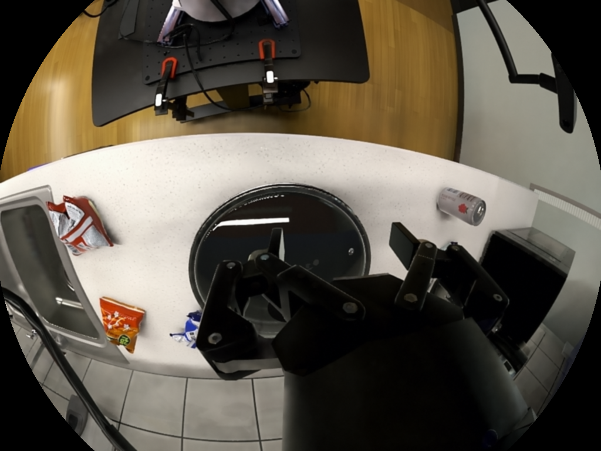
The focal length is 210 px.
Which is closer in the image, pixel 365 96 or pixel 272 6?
pixel 272 6

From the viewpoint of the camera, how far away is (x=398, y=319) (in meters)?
0.07

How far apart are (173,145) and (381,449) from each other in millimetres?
345

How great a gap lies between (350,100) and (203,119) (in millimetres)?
833

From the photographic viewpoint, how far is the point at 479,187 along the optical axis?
41.8 cm

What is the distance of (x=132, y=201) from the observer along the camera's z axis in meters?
0.27

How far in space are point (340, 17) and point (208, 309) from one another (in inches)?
20.79

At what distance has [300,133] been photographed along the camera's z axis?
42.89 inches

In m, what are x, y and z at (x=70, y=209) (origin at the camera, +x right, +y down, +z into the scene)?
(-0.379, -0.027, 0.195)

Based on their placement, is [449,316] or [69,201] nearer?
[449,316]

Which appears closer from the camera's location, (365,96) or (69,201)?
(69,201)

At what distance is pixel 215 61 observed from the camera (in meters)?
0.27

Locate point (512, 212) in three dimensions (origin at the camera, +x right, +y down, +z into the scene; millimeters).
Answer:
(823, -49, 521)

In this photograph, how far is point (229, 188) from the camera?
0.30m

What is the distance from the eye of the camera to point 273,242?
133 mm

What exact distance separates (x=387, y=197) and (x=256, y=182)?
0.763 ft

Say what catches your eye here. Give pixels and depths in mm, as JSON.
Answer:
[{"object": "orange snack bag", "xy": [127, 316], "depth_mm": 309}, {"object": "red snack bag", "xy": [65, 216], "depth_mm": 204}, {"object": "soda can", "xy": [455, 199], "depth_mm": 340}]

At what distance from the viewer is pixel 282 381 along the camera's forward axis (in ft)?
1.63
